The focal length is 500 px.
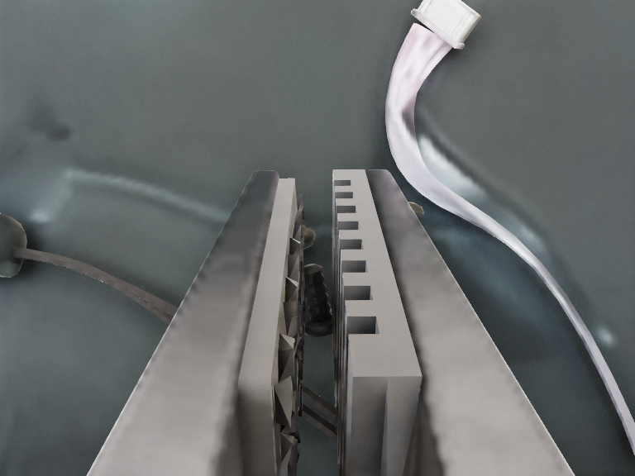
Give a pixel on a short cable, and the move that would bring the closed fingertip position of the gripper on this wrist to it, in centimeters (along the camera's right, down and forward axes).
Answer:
(417, 46), offset (2.1, -4.4, 4.1)

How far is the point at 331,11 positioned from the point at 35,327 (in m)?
0.093

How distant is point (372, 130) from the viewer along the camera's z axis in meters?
0.107

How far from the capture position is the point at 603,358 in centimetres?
8.9

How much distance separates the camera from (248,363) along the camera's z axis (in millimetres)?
31

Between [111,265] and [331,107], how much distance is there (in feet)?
0.185

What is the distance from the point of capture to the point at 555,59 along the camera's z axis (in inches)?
4.45

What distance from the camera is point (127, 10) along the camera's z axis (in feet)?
0.383

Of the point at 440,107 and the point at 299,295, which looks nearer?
the point at 299,295

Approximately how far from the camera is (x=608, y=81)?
11.1 centimetres

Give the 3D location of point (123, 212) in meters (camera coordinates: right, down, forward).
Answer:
(-0.039, -0.005, 0.102)

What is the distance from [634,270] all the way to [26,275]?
0.390ft

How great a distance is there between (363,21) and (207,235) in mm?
62

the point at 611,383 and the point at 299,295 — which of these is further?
the point at 611,383

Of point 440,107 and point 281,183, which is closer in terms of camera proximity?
point 281,183

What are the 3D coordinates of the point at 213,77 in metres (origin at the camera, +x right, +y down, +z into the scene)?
(-0.023, -0.036, 0.111)

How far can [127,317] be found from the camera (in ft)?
0.312

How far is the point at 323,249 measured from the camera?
99 mm
